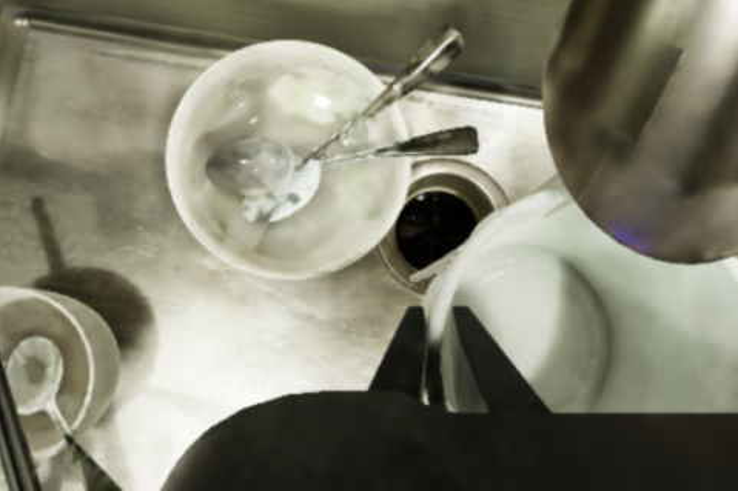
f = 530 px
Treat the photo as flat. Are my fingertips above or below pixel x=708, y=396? above
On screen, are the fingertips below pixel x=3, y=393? no
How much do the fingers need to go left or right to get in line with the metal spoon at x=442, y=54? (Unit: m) right 0.022
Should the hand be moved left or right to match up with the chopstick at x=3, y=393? left
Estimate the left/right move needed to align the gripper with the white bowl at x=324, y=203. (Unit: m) left 0.059
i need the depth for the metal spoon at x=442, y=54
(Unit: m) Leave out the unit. 0.346
